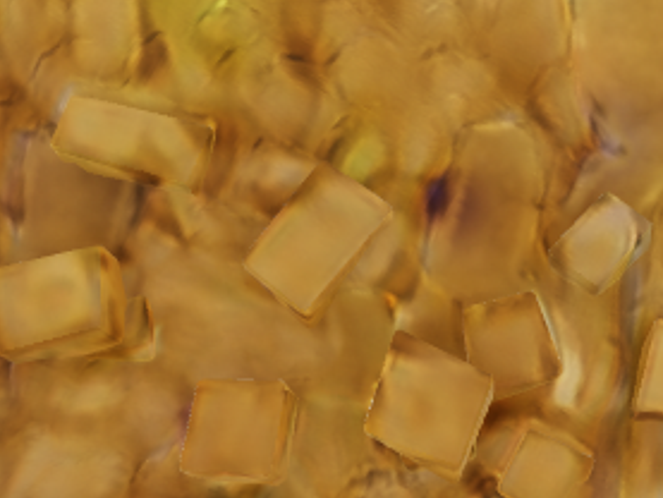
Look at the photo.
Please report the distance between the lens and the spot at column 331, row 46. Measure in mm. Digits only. 225
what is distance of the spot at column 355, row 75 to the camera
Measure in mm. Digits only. 221
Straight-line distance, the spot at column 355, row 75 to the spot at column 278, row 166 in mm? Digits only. 23
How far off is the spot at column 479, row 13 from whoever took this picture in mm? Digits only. 241
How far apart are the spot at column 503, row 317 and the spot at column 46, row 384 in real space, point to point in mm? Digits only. 83
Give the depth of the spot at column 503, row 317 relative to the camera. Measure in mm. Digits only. 214
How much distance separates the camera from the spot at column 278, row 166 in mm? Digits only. 216
